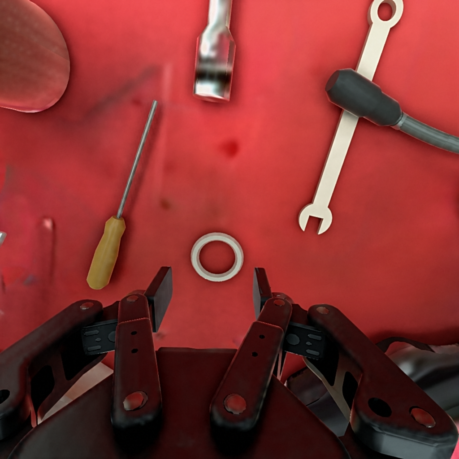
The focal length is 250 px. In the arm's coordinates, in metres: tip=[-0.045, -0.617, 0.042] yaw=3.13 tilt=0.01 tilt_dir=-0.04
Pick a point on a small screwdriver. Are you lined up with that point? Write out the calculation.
Small screwdriver: at (108, 244)
Going straight down, the gripper lands at: (216, 257)
Error right in the picture ≈ -0.078 m
Error up in the picture ≈ 0.013 m
Picture right, in the arm's axes = (cos(yaw), sin(yaw)) = (cos(3.13), sin(3.13)) = (-1.000, 0.012)
Picture up, in the arm's axes = (-sin(yaw), cos(yaw)) = (-0.012, -1.000)
Move = error right · picture right + error up · picture up = -0.078 · (-1.000, 0.012) + 0.013 · (-0.012, -1.000) = (0.078, -0.014) m
Goal = tip + move = (-0.045, -0.617) + (0.078, -0.014) = (0.033, -0.631) m
Distance to move = √(0.078² + (-0.014)²) = 0.079 m
Lined up (within 0.02 m)? 0.079 ≥ 0.02, so no
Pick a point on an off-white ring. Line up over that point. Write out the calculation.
Off-white ring: at (199, 243)
Going straight down, the gripper lands at: (216, 257)
Error right in the picture ≈ -0.013 m
Error up in the picture ≈ 0.013 m
Picture right, in the arm's axes = (cos(yaw), sin(yaw)) = (cos(3.13), sin(3.13)) = (-1.000, 0.012)
Picture up, in the arm's axes = (-sin(yaw), cos(yaw)) = (-0.012, -1.000)
Move = error right · picture right + error up · picture up = -0.013 · (-1.000, 0.012) + 0.013 · (-0.012, -1.000) = (0.013, -0.013) m
Goal = tip + move = (-0.045, -0.617) + (0.013, -0.013) = (-0.032, -0.630) m
Distance to move = √(0.013² + (-0.013)²) = 0.018 m
Lined up already (within 0.02 m)? 0.018 < 0.02, so yes
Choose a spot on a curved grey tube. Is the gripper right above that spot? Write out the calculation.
Curved grey tube: at (342, 86)
Going straight down, the gripper lands at: (216, 257)
Error right in the picture ≈ 0.071 m
Error up in the picture ≈ 0.117 m
Picture right, in the arm's axes = (cos(yaw), sin(yaw)) = (cos(3.13), sin(3.13)) = (-1.000, 0.012)
Picture up, in the arm's axes = (-sin(yaw), cos(yaw)) = (-0.012, -1.000)
Move = error right · picture right + error up · picture up = 0.071 · (-1.000, 0.012) + 0.117 · (-0.012, -1.000) = (-0.072, -0.116) m
Goal = tip + move = (-0.045, -0.617) + (-0.072, -0.116) = (-0.117, -0.733) m
Distance to move = √((-0.072)² + (-0.116)²) = 0.137 m
Lined up (within 0.02 m)? 0.137 ≥ 0.02, so no
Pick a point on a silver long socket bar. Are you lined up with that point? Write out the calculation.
Silver long socket bar: at (210, 64)
Going straight down, the gripper lands at: (216, 257)
Error right in the picture ≈ -0.003 m
Error up in the picture ≈ 0.127 m
Picture right, in the arm's axes = (cos(yaw), sin(yaw)) = (cos(3.13), sin(3.13)) = (-1.000, 0.012)
Picture up, in the arm's axes = (-sin(yaw), cos(yaw)) = (-0.012, -1.000)
Move = error right · picture right + error up · picture up = -0.003 · (-1.000, 0.012) + 0.127 · (-0.012, -1.000) = (0.001, -0.127) m
Goal = tip + move = (-0.045, -0.617) + (0.001, -0.127) = (-0.044, -0.744) m
Distance to move = √(0.001² + (-0.127)²) = 0.127 m
Lined up (within 0.02 m)? 0.127 ≥ 0.02, so no
